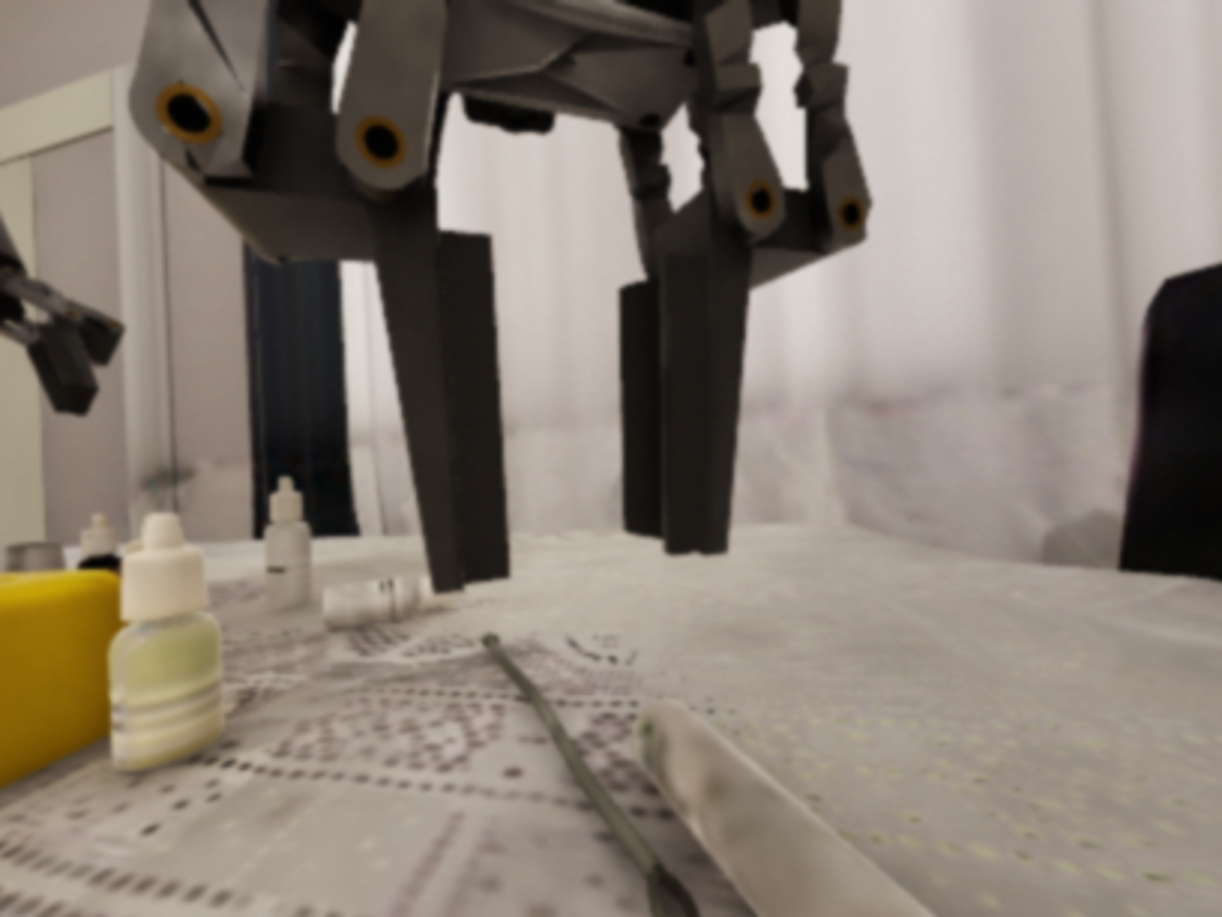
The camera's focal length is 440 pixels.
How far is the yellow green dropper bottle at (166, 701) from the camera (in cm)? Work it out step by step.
Physical size ≈ 3.8 cm
Opposite edges: (163, 617), (169, 760)
Size in the image = sqrt((169 - 163)^2 + (760 - 617)^2) = 143 px
Distance from the camera = focal length * physical size / size in the image = 440 * 3.8 / 143 = 11.7 cm
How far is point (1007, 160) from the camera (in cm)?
68.3
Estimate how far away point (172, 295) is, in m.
1.20
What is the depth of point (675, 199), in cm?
79.6
